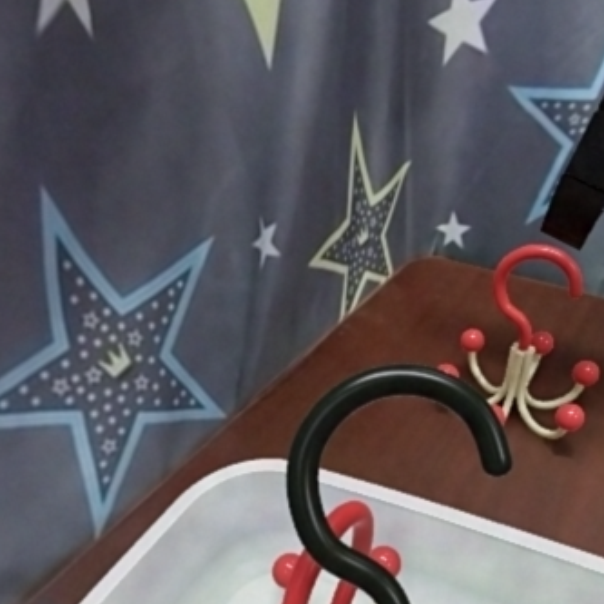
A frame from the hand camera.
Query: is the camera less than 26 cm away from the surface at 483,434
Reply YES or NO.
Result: YES
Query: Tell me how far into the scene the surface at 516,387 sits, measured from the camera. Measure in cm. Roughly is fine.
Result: 38 cm.
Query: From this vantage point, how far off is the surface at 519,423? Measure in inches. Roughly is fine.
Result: Roughly 15 in.
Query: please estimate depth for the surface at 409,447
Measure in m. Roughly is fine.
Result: 0.37 m, roughly.
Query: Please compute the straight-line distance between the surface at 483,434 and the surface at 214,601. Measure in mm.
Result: 232 mm
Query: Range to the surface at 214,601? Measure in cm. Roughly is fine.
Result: About 28 cm.
